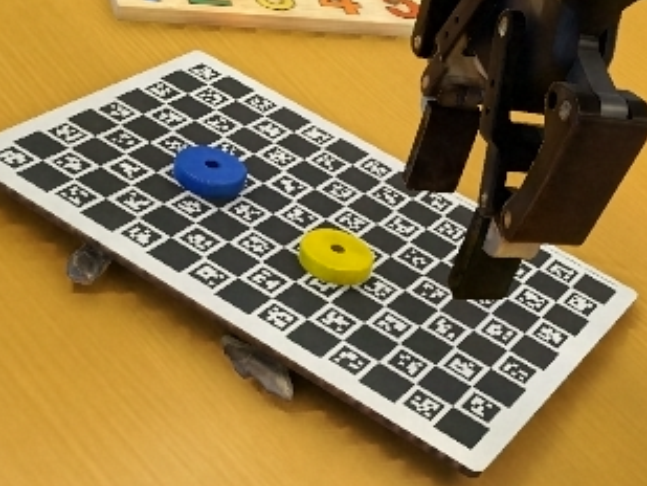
From the lens, the yellow disc at pixel [352, 267] is about 680 mm away.
Between the yellow disc at pixel [352, 267] and the checkered board at pixel [145, 218], the distance is 104 mm.
The distance from the camera to the checkered board at pixel [145, 218] comes out to 686 mm.
From the lens, the spot at [59, 126] is about 736 mm away.
The depth of the blue disc at pixel [222, 172] is 721 mm.
Out of the spot at [352, 112] and the spot at [518, 285], closest to the camera is the spot at [518, 285].
Measured from the camera, the closer of the wooden number board at pixel [371, 9] and the spot at [3, 271] is the spot at [3, 271].
Measured from the camera, the spot at [365, 229] is 730 mm away.
